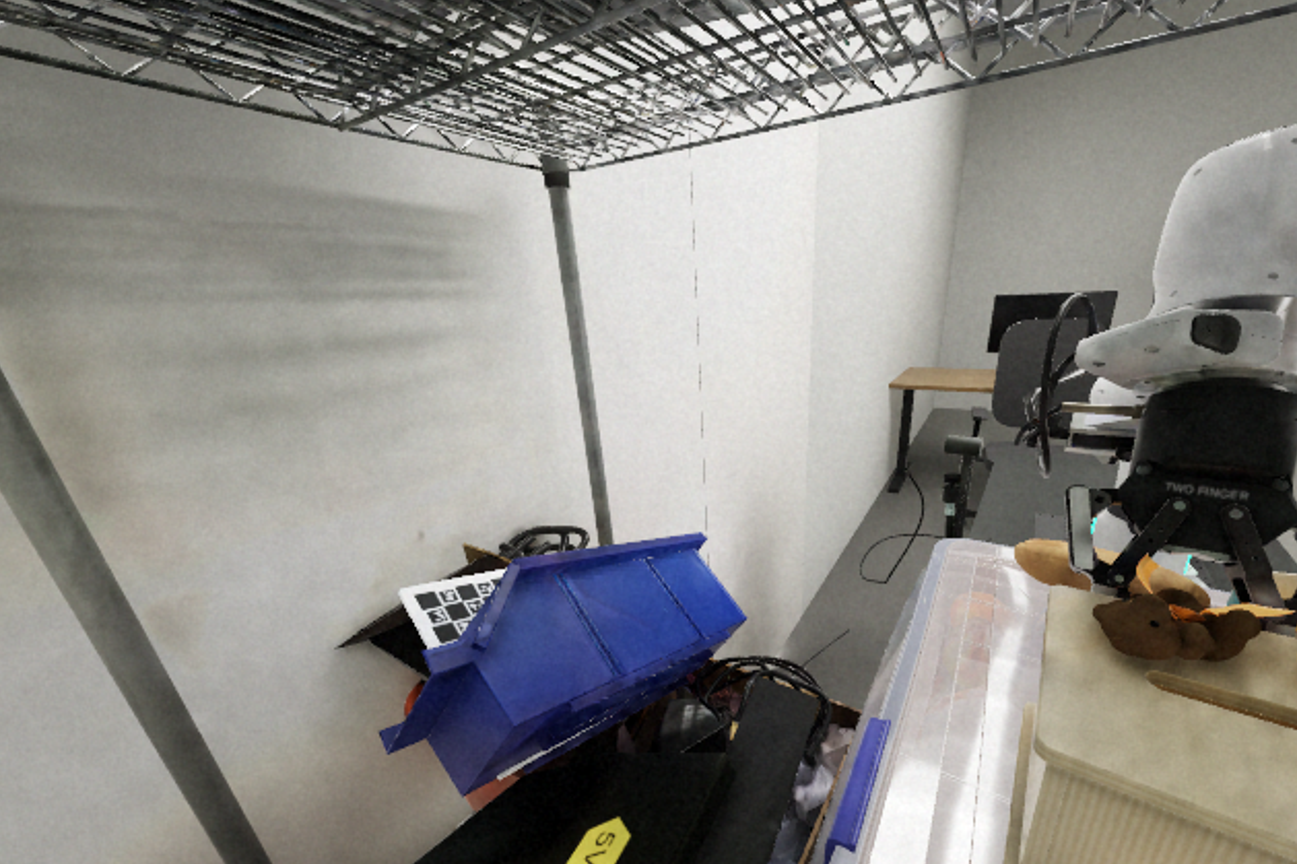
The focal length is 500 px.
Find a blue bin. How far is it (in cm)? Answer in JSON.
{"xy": [629, 629], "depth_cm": 45.7}
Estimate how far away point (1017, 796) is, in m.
0.298
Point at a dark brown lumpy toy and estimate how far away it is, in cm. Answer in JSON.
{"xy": [1164, 613], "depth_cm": 25.0}
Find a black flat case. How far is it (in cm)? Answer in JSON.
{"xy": [539, 809], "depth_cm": 39.9}
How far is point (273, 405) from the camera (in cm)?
46.6
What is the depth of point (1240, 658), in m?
0.257
